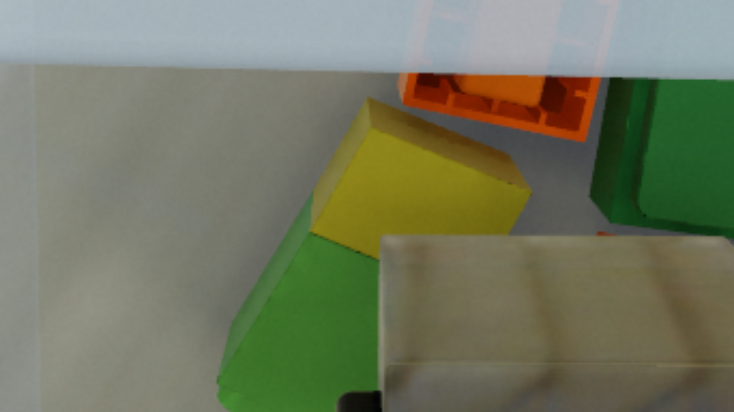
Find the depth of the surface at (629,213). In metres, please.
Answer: 0.222 meters.
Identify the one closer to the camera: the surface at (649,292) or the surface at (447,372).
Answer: The surface at (447,372).
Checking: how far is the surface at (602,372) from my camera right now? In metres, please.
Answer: 0.137 meters.
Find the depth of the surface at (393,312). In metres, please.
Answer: 0.152 meters.
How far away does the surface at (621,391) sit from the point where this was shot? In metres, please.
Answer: 0.138 meters.
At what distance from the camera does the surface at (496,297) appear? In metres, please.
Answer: 0.158 meters.
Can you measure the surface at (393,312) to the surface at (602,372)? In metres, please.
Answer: 0.027 meters.
